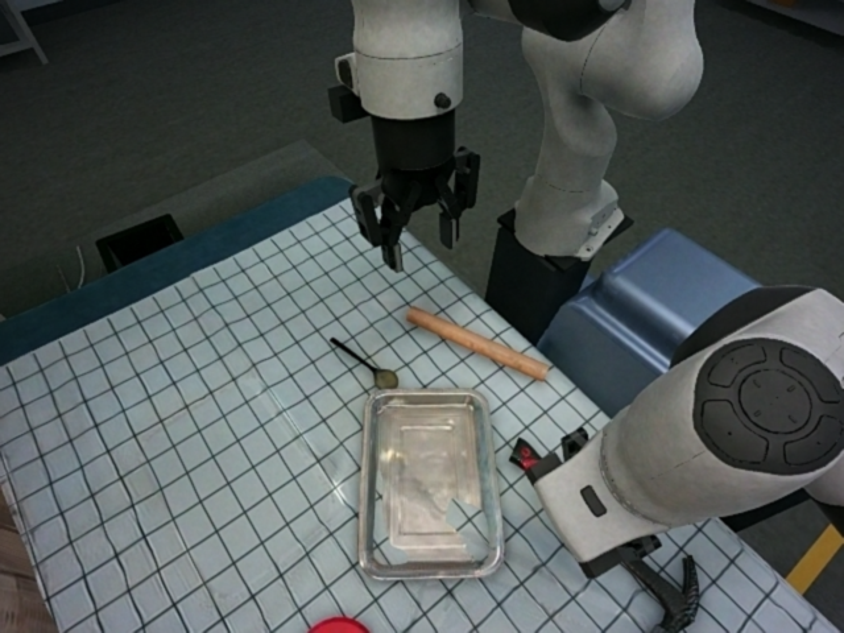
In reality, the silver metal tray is 7.1 in wide.
